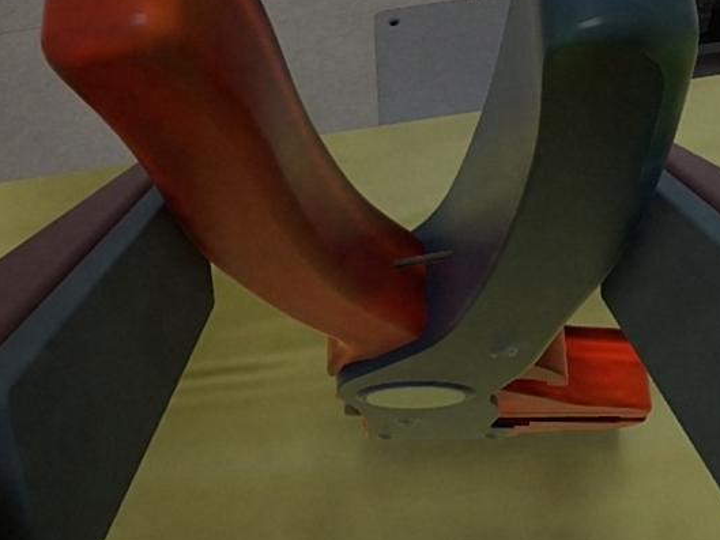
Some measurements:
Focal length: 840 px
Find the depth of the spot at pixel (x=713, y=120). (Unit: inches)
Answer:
11.7 in
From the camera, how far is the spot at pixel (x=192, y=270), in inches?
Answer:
3.9 in
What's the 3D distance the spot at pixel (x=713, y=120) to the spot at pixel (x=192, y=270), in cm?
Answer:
24.7 cm
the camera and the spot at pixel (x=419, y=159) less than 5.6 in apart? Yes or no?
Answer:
No
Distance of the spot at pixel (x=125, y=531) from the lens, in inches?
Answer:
9.4 in
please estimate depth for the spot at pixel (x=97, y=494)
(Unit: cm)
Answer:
6.5 cm
